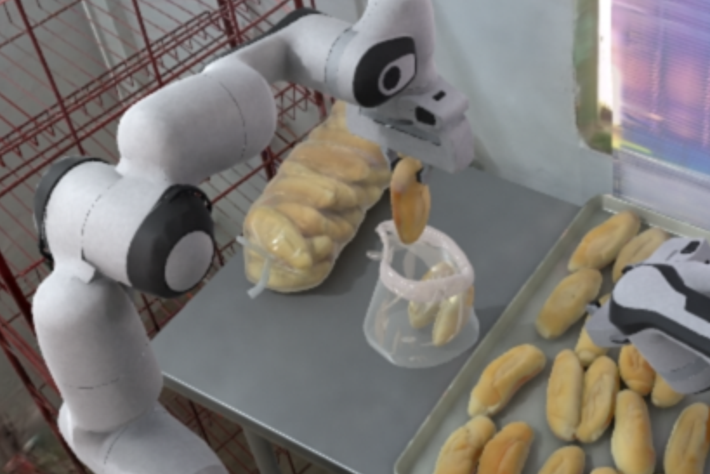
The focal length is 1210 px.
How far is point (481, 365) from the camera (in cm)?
192.8
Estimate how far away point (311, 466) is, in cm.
292.0
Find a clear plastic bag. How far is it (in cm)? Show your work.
Pixel: (414, 329)
Endpoints: (373, 293), (466, 297)
Size in the image = sqrt((466 - 373)^2 + (297 - 293)^2) = 93 px
Physical size: about 15.3 cm
Distance = focal length * physical size / size in the image = 1210 * 15.3 / 93 = 199.1 cm
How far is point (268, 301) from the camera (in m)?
2.079
